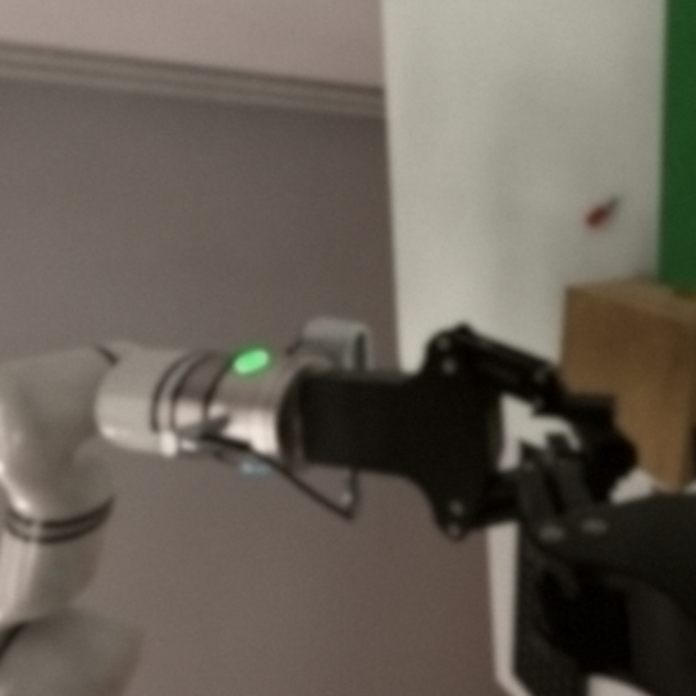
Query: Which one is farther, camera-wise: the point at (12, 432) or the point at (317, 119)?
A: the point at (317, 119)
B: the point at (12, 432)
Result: A
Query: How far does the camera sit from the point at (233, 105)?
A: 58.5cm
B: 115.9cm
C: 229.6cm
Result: B
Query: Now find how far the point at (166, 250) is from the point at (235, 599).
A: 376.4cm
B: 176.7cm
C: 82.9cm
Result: C
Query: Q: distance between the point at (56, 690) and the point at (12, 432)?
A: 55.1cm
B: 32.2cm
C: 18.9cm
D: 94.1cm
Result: C
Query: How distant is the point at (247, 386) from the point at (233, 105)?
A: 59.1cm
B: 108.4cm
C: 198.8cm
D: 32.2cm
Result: B
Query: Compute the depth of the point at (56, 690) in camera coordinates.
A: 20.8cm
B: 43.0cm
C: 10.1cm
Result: B
